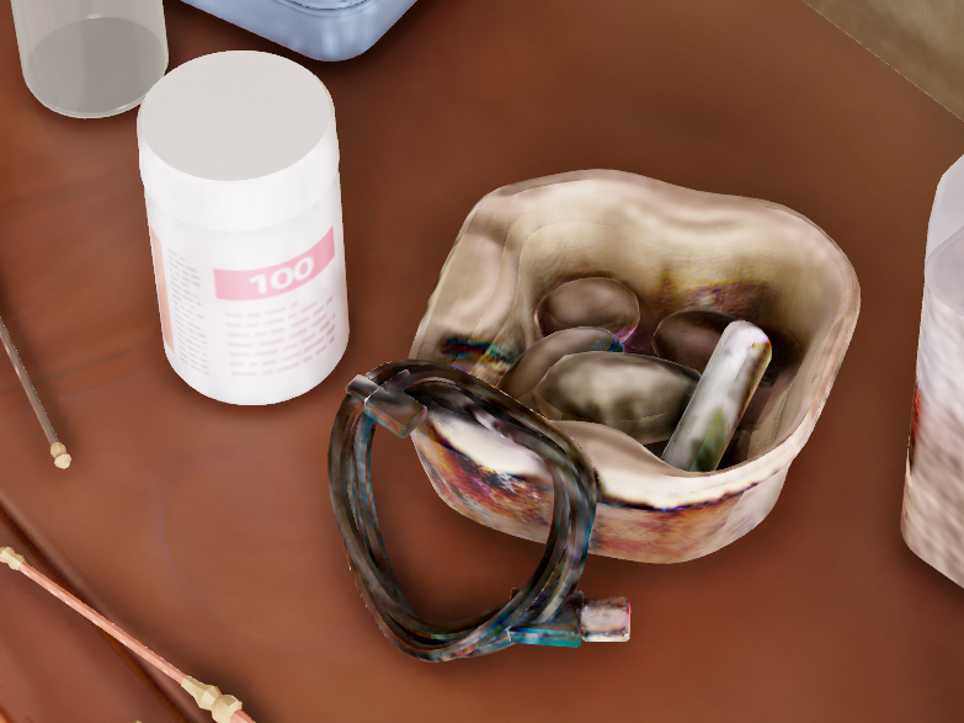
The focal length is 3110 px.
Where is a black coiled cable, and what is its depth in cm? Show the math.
Pixel: (378, 586)
Opposite edges: (426, 359), (507, 647)
Span in pixels = √((507 - 426)² + (647 - 359)²) = 299 px
Physical span ≈ 7.7 cm
Depth = focal length × physical span / span in pixels = 3110 × 7.7 / 299 = 80.1 cm
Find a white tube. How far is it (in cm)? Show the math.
Pixel: (701, 447)
Opposite edges: (696, 387), (744, 411)
Span in pixels = √((744 - 696)² + (411 - 387)²) = 54 px
Physical span ≈ 1.4 cm
Depth = focal length × physical span / span in pixels = 3110 × 1.4 / 54 = 80.6 cm
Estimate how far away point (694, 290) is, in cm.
86.6
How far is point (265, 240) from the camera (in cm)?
83.1
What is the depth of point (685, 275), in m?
0.86
